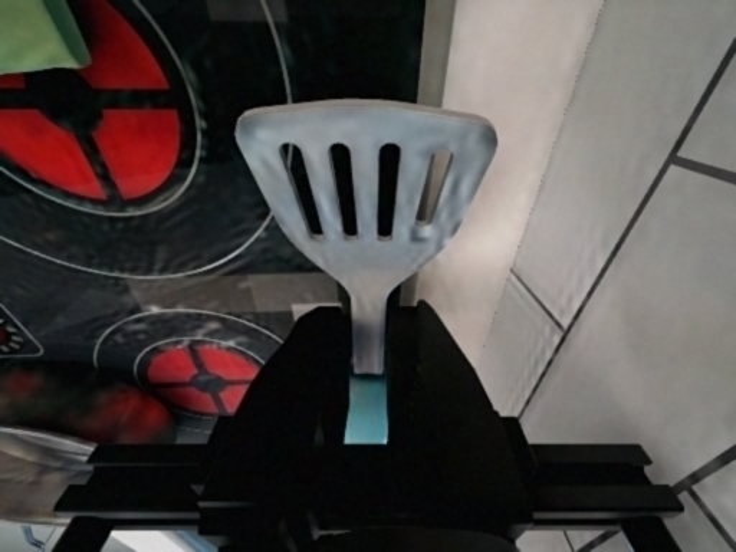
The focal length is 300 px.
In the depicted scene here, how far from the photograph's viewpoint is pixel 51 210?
88 mm

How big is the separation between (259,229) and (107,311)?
0.070 meters

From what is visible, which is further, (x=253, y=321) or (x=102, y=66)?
(x=253, y=321)

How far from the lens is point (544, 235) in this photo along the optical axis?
0.314 ft

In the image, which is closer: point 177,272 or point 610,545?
point 610,545

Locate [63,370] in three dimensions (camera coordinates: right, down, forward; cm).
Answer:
(-12.2, 3.8, 12.1)

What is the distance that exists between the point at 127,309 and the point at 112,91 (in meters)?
0.074

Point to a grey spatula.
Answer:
(367,131)

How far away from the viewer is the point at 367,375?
9.1cm

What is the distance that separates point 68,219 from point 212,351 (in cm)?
6.6

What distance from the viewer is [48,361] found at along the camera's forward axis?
12.4cm

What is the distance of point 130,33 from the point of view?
6.6cm

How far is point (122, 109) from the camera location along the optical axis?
7.4 centimetres

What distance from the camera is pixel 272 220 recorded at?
3.70 inches

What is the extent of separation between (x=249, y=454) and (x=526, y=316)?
3.82 inches

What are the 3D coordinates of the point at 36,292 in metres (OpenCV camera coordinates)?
(-0.115, 0.006, 0.104)

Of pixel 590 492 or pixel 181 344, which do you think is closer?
pixel 590 492

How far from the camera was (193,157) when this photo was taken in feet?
0.268
